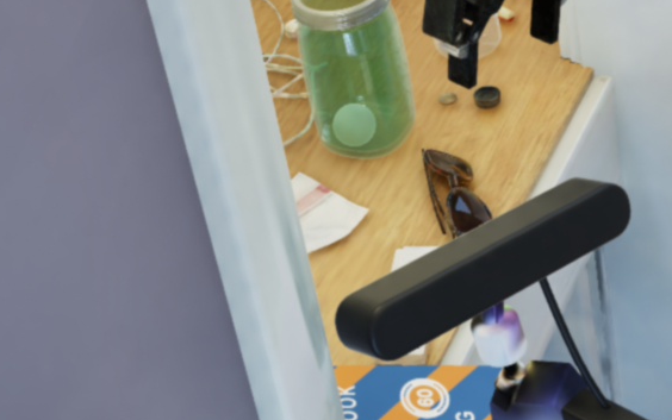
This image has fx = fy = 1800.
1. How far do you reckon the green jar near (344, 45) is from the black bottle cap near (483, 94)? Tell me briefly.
approx 18.7 cm
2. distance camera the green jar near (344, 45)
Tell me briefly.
The green jar near (344, 45) sits about 157.8 cm away.
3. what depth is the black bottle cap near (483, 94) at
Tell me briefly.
170.5 cm.
